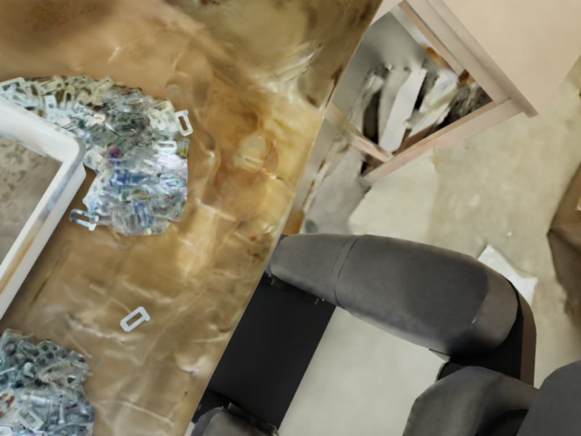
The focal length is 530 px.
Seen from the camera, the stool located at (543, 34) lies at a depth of 79.2 centimeters.
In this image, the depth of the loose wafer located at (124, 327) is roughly 22.5 centimeters.
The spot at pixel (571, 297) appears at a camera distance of 144.5 centimeters.
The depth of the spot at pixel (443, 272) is 48.4 centimeters.
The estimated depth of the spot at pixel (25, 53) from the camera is 23.3 centimeters.
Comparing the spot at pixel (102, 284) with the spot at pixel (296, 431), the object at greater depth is the spot at pixel (296, 431).
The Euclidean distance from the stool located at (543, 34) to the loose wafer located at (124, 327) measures 79.2 centimeters.
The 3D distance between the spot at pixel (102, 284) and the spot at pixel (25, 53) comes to 10.7 centimeters.
